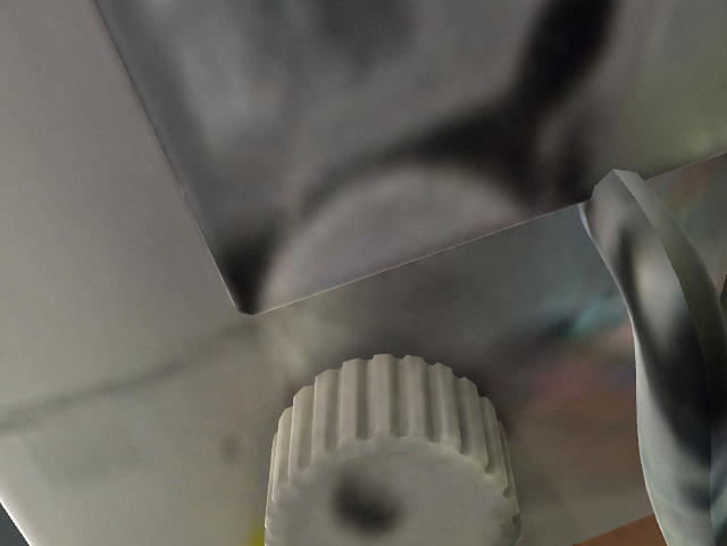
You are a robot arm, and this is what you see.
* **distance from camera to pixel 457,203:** 12 centimetres
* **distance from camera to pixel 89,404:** 15 centimetres
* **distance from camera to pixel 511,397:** 15 centimetres
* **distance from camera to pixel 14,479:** 16 centimetres
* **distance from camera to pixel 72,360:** 14 centimetres
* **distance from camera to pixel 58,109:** 13 centimetres
